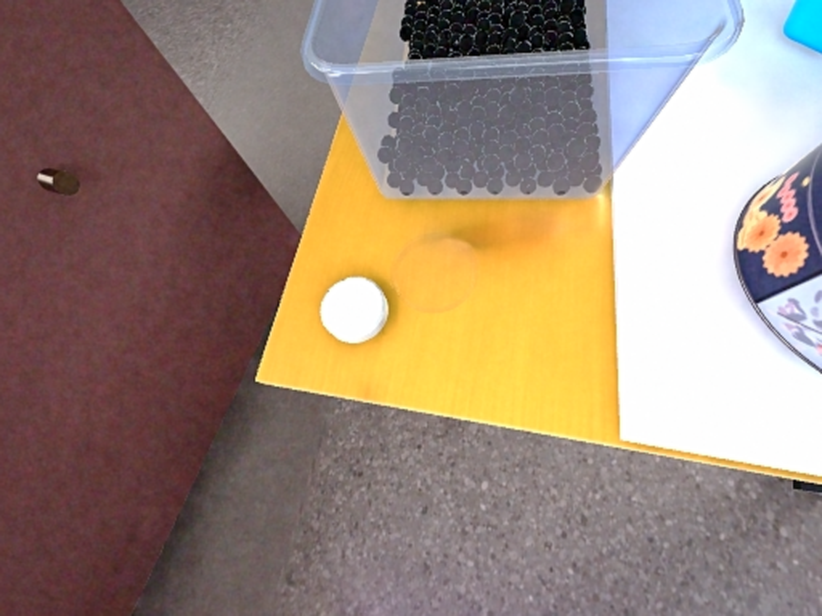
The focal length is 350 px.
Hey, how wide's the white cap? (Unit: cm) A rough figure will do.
5 centimeters.

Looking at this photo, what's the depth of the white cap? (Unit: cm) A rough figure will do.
27 centimeters.

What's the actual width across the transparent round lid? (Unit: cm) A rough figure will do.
7 centimeters.

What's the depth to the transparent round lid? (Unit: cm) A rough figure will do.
28 centimeters.

